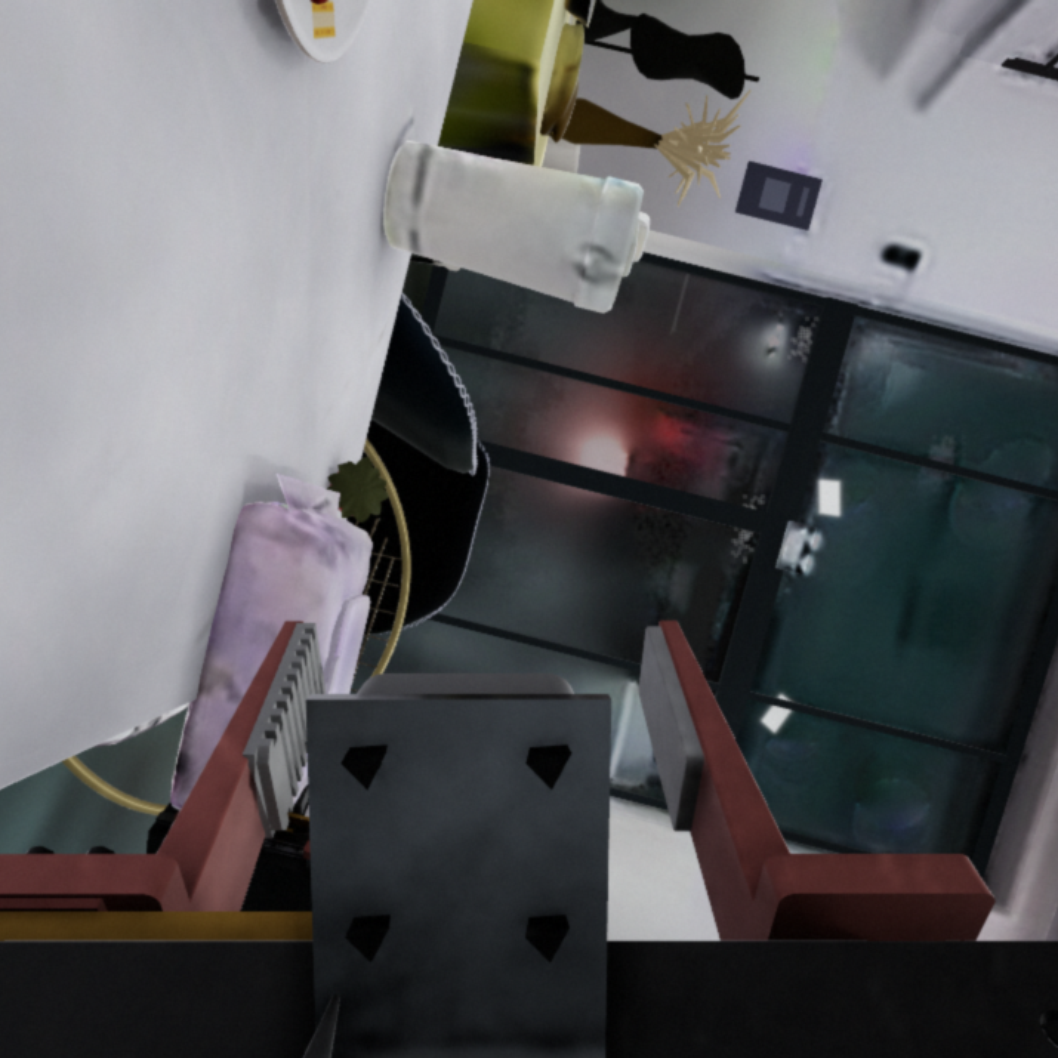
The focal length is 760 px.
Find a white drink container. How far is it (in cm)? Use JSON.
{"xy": [440, 222], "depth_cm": 49.1}
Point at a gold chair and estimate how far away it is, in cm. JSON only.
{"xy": [388, 650], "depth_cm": 115.6}
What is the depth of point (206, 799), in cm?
11.8
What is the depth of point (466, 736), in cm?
6.8
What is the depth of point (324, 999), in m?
0.07
